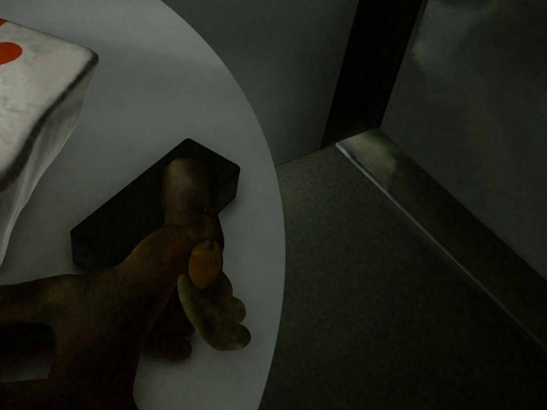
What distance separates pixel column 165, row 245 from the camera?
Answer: Seen from the camera, pixel column 165, row 245 lies at a depth of 402 millimetres.
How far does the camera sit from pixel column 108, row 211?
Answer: Pixel column 108, row 211 lies at roughly 457 millimetres from the camera.
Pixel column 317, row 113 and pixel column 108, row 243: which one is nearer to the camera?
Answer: In the depth comparison of pixel column 317, row 113 and pixel column 108, row 243, the closer one is pixel column 108, row 243.
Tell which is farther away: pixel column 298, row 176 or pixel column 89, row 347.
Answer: Of the pair pixel column 298, row 176 and pixel column 89, row 347, the one farther out is pixel column 298, row 176.
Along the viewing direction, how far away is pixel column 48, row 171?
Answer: Pixel column 48, row 171 lies at roughly 517 millimetres from the camera.
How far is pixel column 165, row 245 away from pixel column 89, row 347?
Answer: The distance of pixel column 165, row 245 from pixel column 89, row 347 is about 72 millimetres.
